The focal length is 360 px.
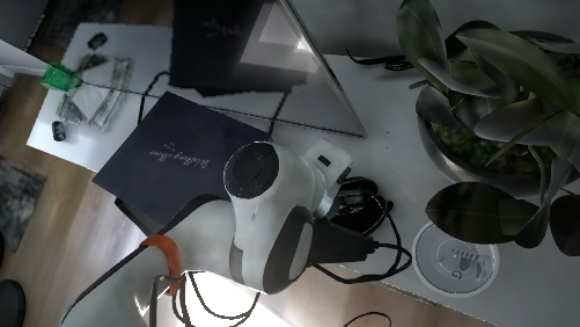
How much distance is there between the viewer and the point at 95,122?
3.837 feet

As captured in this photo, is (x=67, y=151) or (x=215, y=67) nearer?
(x=215, y=67)

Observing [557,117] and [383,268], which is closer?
[557,117]

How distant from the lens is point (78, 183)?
2093 mm

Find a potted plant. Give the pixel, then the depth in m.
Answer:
[476, 115], 0.382 m

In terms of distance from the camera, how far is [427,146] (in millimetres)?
509

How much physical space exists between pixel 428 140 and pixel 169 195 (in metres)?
0.51

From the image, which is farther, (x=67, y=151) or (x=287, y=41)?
(x=67, y=151)

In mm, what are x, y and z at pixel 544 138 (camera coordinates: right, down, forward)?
(208, -20, 290)

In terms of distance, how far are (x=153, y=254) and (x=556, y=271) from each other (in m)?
0.62

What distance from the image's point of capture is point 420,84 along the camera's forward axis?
1.470ft

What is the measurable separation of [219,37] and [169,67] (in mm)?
253

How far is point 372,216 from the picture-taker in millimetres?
726

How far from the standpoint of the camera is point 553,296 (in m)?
0.58

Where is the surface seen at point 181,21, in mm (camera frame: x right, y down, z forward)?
(-147, -192, 483)

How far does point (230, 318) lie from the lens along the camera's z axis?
2.016ft

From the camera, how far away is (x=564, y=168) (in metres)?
0.32

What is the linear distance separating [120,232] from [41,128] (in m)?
0.73
